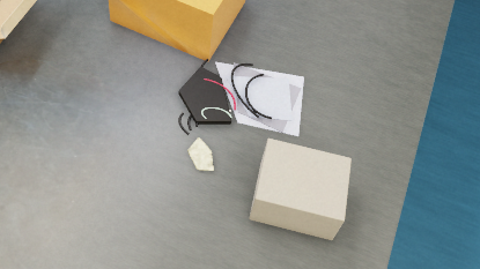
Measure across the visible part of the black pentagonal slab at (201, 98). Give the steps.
Physical size ~ 11.4 cm
Edges: (184, 103), (225, 93)
Apparent size = sqrt((225 - 184)**2 + (103 - 93)**2) = 42 px
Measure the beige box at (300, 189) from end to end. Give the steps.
Physical size ~ 20.1 cm
Edges: (258, 179), (346, 200)
Apparent size = sqrt((346 - 258)**2 + (200 - 179)**2) = 90 px
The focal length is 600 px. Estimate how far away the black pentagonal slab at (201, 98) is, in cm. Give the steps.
Depth = focal length * physical size / apparent size = 600 * 11.4 / 42 = 162.9 cm
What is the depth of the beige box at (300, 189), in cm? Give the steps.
Depth = focal length * physical size / apparent size = 600 * 20.1 / 90 = 134.0 cm
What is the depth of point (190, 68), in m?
1.68
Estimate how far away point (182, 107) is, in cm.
159.8
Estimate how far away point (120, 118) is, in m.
1.56
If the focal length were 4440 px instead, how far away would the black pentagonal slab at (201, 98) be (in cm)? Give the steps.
Depth = focal length * physical size / apparent size = 4440 * 11.4 / 42 = 1205.1 cm
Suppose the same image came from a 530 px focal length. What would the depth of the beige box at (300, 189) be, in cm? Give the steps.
Depth = focal length * physical size / apparent size = 530 * 20.1 / 90 = 118.4 cm
